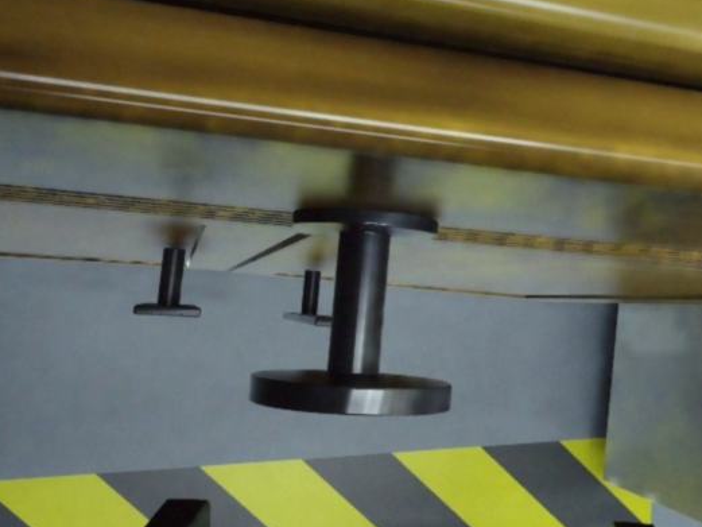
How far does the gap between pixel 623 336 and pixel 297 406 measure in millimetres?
774

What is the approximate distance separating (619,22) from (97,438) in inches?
31.73

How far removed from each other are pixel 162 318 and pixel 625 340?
45.5cm

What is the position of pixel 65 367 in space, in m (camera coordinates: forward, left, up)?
(0.851, 0.251, -0.090)

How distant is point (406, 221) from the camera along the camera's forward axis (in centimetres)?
18.7

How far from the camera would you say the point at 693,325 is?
0.767m

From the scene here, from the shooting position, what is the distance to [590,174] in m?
0.125

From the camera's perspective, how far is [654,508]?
37.53 inches

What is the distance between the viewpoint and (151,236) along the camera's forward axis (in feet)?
1.450

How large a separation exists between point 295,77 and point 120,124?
23 millimetres

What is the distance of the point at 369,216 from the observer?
0.606ft

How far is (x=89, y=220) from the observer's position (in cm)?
36.5

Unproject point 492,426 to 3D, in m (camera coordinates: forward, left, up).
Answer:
(0.923, -0.148, -0.168)

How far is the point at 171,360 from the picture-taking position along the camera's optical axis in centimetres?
86.8

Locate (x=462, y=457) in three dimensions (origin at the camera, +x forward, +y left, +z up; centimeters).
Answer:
(91.5, -11.6, -19.7)

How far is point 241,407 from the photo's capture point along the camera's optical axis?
87.8 cm
